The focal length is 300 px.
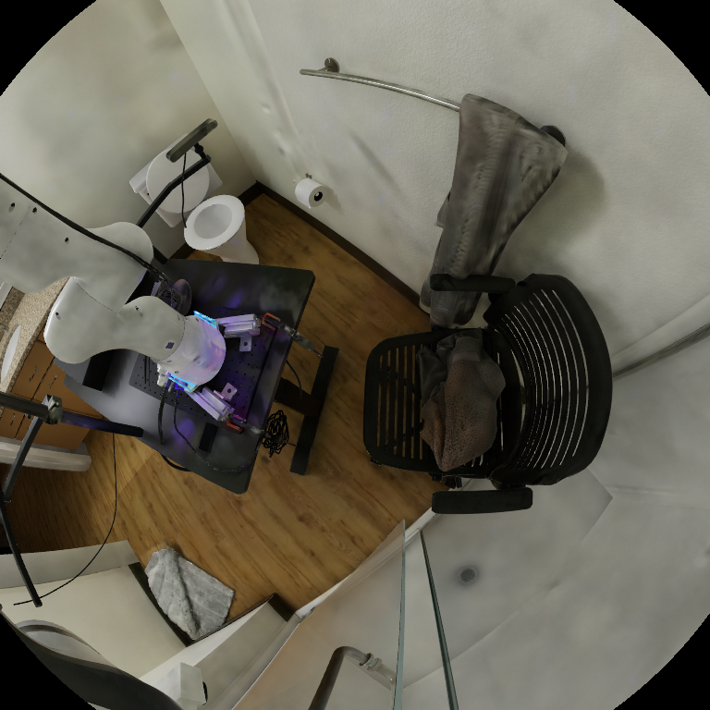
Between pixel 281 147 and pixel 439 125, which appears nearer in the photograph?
pixel 439 125

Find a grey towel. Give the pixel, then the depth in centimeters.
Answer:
(484, 189), 45.7 centimeters

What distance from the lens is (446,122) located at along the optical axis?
0.510 m

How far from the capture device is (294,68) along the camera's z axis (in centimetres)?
64.2

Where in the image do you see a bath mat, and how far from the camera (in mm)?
(167, 579), 1167 mm

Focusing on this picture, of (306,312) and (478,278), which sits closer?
(478,278)

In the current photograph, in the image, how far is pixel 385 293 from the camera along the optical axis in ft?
5.092

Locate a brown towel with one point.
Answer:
[459, 428]

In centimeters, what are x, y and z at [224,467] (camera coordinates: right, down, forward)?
(-31.2, 26.8, 64.2)

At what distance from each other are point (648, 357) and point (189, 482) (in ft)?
6.491

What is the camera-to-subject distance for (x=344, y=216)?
1.333 meters

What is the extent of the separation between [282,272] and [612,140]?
0.809 meters

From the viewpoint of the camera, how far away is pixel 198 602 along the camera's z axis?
1.148 m

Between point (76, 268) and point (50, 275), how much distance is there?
40mm

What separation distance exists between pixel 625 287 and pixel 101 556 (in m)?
2.522

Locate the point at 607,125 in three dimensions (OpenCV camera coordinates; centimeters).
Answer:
(39.2, -35.6, 25.1)

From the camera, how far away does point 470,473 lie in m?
0.782

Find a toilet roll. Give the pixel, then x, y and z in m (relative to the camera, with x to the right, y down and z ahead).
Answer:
(304,186), at (-0.220, -0.736, 1.167)

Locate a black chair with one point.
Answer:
[511,468]

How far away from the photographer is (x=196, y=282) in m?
0.837

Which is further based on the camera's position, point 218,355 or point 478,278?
point 478,278

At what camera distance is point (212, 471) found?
0.642 meters
